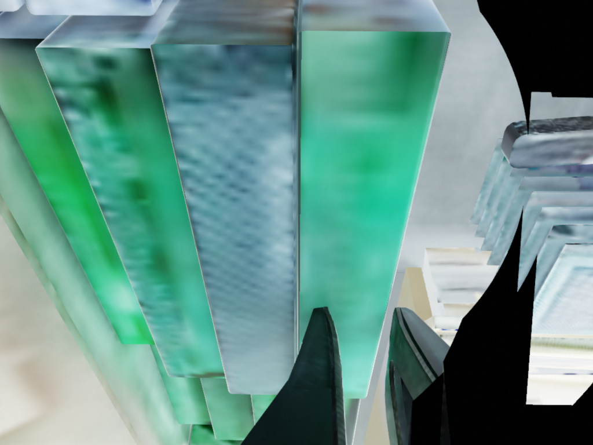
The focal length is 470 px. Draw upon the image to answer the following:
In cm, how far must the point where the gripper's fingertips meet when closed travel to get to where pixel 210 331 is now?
4.6

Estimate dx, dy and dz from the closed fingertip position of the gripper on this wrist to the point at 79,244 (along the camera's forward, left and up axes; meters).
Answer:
(0.020, 0.075, 0.020)

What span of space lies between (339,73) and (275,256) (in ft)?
0.145

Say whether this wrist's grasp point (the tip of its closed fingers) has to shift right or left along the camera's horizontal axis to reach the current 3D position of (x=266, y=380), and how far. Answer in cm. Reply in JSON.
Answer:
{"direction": "left", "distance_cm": 2.3}

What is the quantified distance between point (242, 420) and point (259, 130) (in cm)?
18.6

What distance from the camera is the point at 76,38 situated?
78 mm

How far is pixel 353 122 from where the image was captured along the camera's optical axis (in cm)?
7.4

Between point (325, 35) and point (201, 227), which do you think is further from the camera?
point (201, 227)

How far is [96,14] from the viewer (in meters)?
0.076

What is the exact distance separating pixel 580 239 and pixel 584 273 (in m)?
0.024

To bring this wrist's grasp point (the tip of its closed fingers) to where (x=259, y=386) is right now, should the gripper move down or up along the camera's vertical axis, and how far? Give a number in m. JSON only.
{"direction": "down", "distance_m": 0.024}

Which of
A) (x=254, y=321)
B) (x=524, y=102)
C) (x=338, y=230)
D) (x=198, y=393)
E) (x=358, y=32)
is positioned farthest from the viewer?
(x=198, y=393)

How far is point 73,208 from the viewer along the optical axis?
122mm

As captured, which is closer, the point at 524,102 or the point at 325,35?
the point at 524,102

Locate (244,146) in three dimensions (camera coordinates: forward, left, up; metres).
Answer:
(0.080, 0.009, 0.013)

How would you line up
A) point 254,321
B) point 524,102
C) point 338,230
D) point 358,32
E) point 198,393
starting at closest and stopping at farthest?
1. point 524,102
2. point 358,32
3. point 338,230
4. point 254,321
5. point 198,393

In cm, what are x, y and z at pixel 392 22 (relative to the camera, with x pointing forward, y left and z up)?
(6.6, -1.4, 2.8)

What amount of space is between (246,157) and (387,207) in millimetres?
27

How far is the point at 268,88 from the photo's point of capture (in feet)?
0.236

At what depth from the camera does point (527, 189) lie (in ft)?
1.228

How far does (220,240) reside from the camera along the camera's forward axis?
0.317 ft

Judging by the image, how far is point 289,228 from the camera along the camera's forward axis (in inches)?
3.69

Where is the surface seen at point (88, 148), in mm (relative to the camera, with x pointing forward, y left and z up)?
(90, 40, 14)

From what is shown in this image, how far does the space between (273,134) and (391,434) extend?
0.228ft

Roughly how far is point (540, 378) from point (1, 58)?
58.3cm

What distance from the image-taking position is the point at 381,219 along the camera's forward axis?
0.089 m
